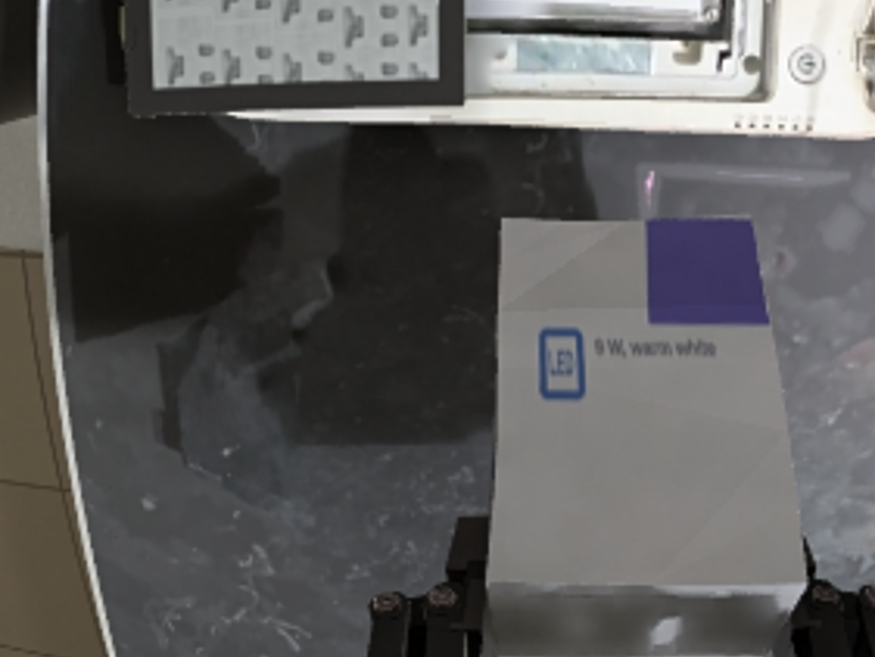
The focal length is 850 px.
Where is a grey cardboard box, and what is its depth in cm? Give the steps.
Location: (611, 440)
Opposite edges: (492, 464), (790, 459)
Span in the image = √((790 - 492)² + (464 - 459)²) = 298 px
Actual span ≈ 5.3 cm
Depth = focal length · actual span / span in the image = 850 · 5.3 / 298 = 15.1 cm
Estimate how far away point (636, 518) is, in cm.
13.9
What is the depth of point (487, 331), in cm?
26.7
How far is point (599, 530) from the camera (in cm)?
13.8
